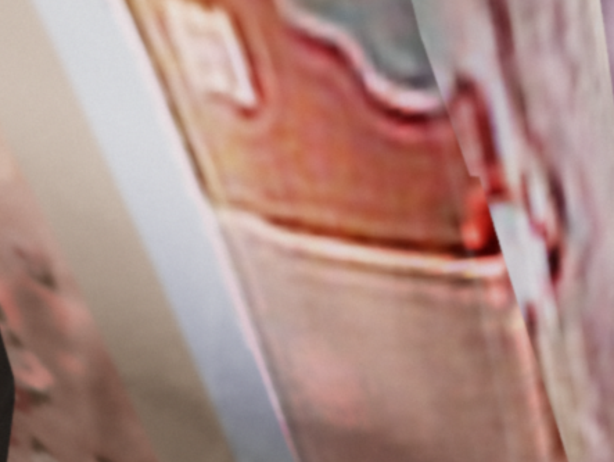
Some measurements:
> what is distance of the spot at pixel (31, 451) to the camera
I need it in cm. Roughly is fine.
18
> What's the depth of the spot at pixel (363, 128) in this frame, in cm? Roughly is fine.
11
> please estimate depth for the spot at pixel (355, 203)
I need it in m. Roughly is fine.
0.12
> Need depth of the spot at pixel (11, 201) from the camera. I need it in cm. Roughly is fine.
15
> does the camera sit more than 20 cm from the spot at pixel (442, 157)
no
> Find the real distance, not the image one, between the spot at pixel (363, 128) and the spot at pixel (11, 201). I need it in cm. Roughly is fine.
5
